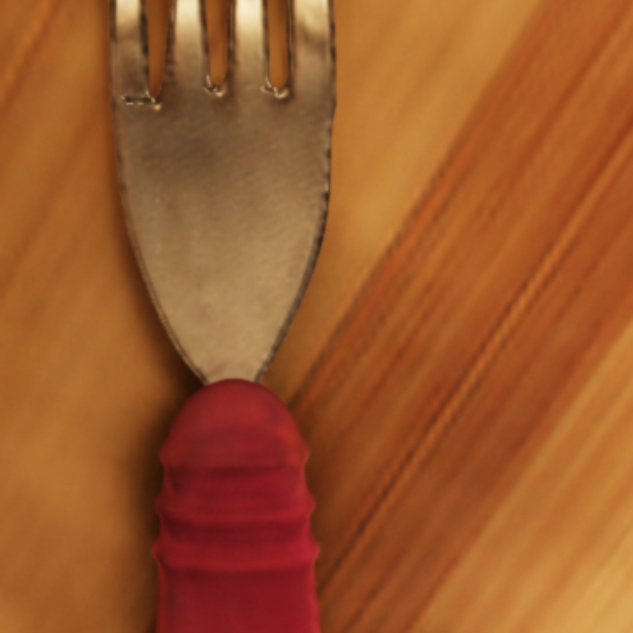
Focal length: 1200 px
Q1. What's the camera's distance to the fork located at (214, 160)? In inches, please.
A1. Roughly 5.5in.

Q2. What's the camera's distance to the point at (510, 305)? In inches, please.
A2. Roughly 5.8in.

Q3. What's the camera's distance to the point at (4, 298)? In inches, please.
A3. Roughly 5.7in.

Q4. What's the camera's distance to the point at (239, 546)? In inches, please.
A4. Roughly 5.5in.

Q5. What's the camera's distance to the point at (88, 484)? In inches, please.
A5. Roughly 6.0in.

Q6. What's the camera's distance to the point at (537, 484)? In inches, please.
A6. Roughly 6.0in.

